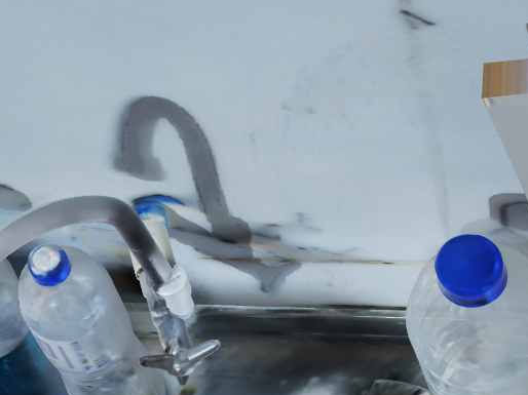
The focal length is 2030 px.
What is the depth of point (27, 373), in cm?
141.4
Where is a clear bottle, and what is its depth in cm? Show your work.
Location: (61, 285)
Edge pixels: (49, 359), (129, 319)
Size in the image = √((129 - 49)² + (359 - 319)²) = 89 px
Actual size ≈ 6.1 cm
Distance from the camera = focal length · actual size / size in the image = 2030 · 6.1 / 89 = 139.1 cm
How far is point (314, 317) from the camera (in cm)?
146.2
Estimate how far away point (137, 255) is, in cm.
125.0
